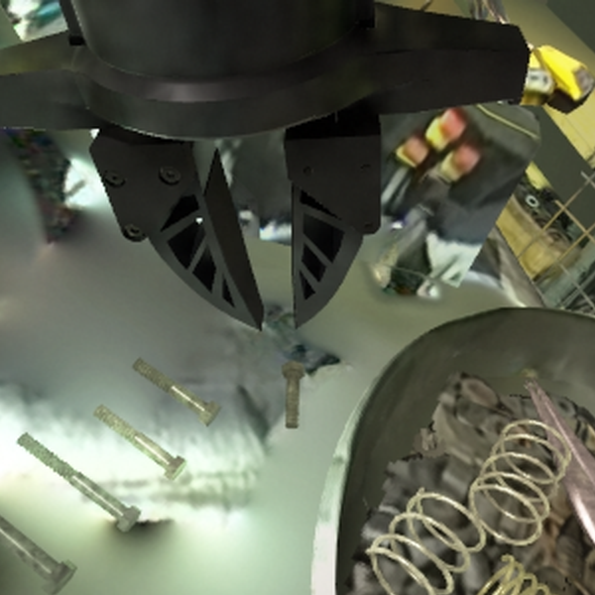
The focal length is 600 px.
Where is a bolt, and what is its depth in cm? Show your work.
Position in the image: (294, 367)
Edges: (293, 360), (293, 427)
Apparent size = 427 − 360 = 67 px
True size ≈ 2.9 cm
Distance from the camera = focal length × true size / apparent size = 600 × 2.9 / 67 = 26.0 cm
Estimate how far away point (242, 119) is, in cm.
13.0
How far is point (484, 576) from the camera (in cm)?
19.0
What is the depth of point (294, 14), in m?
0.121
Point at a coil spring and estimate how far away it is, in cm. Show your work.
Position in the image: (391, 528)
Edges: (390, 523), (450, 571)
Apparent size = √((450 − 390)² + (571 − 523)²) = 77 px
True size ≈ 2.4 cm
Distance from the camera = focal length × true size / apparent size = 600 × 2.4 / 77 = 18.7 cm
